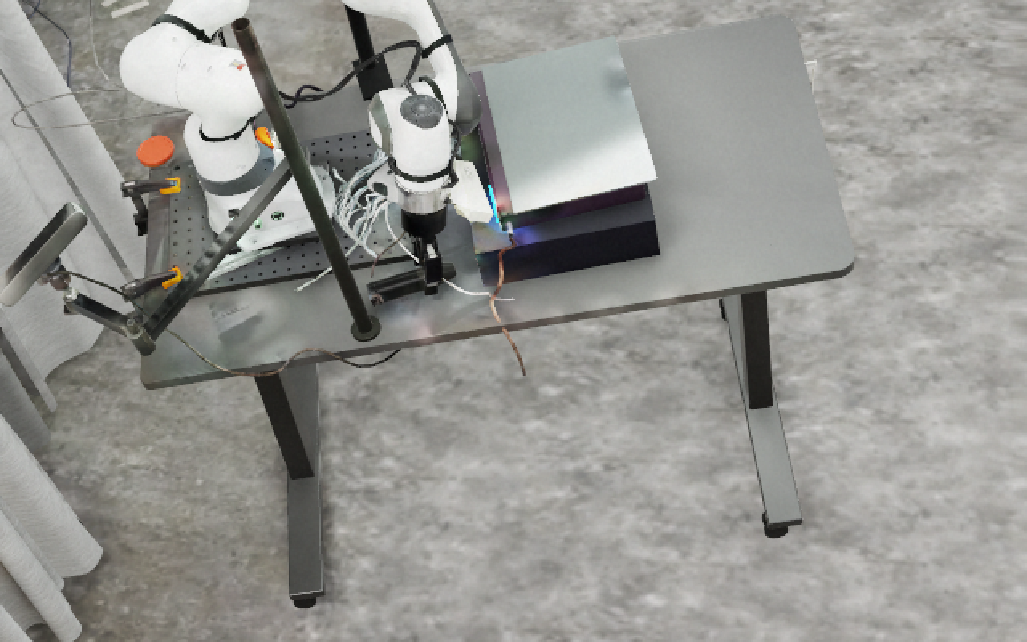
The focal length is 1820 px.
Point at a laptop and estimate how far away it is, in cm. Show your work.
Pixel: (586, 113)
Endpoints: (484, 156), (636, 112)
Size in the image = √((636 − 484)² + (156 − 112)²) = 158 px
Physical size ≈ 26.4 cm
Depth = focal length × physical size / size in the image = 1820 × 26.4 / 158 = 304.1 cm
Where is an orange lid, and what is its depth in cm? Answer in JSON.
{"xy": [154, 151], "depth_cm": 333.3}
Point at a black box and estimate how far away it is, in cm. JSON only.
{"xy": [546, 246], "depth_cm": 297.7}
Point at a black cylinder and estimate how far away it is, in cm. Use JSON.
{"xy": [393, 286], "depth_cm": 302.8}
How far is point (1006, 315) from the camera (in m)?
3.913
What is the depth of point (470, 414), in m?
3.938
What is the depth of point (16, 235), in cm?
382.0
